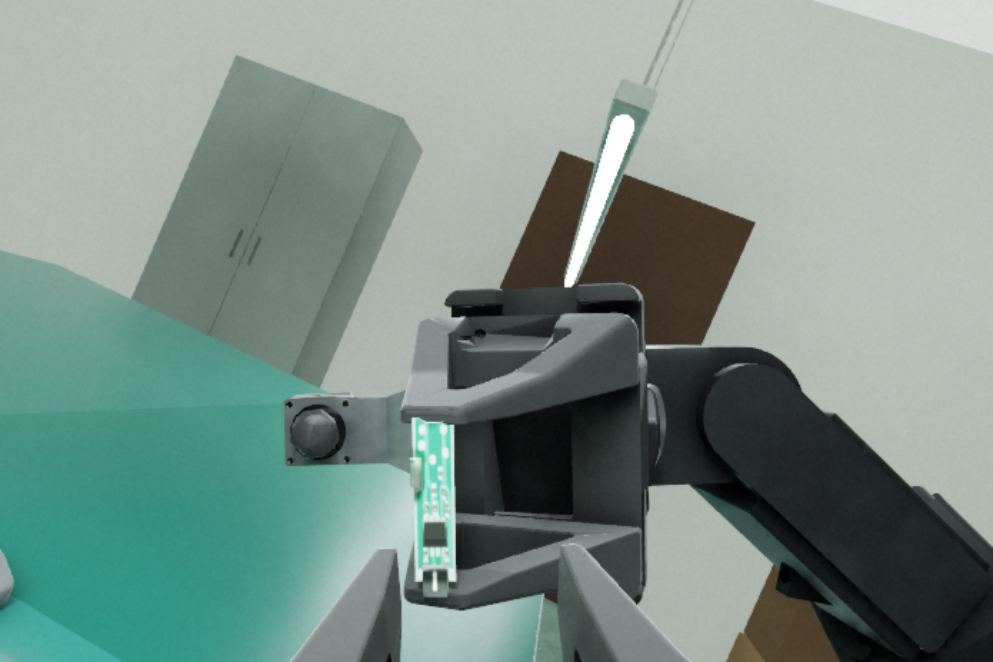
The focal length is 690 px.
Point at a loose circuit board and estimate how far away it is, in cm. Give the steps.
Pixel: (435, 542)
Opposite edges: (431, 421), (434, 597)
Size in the image = √((434 - 431)² + (597 - 421)²) = 176 px
Actual size ≈ 3.6 cm
Distance = focal length × actual size / size in the image = 690 × 3.6 / 176 = 14.1 cm
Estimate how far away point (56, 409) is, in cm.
62.3
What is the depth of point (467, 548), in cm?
20.3
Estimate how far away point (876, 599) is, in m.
0.287
